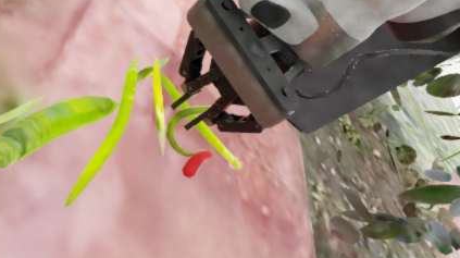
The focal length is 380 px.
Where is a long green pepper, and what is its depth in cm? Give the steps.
Pixel: (45, 129)
Opposite edges: (41, 109), (56, 138)
Span in pixels = sqrt((56 - 41)^2 + (138 - 109)^2) = 33 px
Physical span ≈ 2.8 cm
Depth = focal length * physical span / span in pixels = 380 * 2.8 / 33 = 32.2 cm
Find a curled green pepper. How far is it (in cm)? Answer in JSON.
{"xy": [185, 111], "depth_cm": 47.8}
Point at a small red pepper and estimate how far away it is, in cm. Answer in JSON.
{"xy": [193, 164], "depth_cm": 44.6}
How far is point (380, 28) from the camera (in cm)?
58.4
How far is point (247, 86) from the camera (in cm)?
31.0
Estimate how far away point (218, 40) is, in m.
0.306
